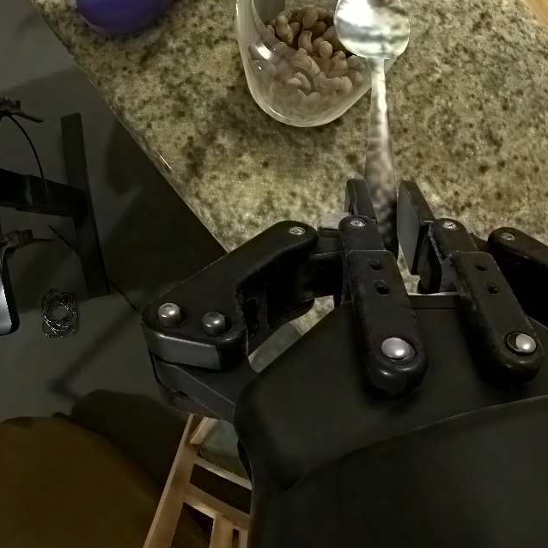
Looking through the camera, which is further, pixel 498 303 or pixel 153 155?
pixel 153 155

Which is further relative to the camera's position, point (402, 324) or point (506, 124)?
point (506, 124)

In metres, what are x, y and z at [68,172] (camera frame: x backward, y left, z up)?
(-1.251, 0.669, 0.307)

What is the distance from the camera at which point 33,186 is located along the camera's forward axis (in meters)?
0.917

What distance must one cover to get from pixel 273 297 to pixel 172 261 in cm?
127.9

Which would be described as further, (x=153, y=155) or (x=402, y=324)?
(x=153, y=155)

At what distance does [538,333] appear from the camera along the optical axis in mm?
85

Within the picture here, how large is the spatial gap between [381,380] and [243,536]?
75.2cm

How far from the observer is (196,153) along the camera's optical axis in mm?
410

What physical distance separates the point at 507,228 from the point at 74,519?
122.1cm

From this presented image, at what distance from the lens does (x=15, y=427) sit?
1005 mm

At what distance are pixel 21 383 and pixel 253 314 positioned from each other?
5.352 ft

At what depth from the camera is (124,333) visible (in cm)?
138.3

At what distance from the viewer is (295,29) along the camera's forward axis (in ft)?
1.145

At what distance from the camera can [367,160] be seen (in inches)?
6.69

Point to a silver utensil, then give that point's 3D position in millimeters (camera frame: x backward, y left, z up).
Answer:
[367, 2], at (-201, -51, 151)

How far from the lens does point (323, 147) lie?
0.414 meters

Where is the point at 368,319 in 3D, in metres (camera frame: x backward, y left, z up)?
(-0.082, -0.018, -0.009)
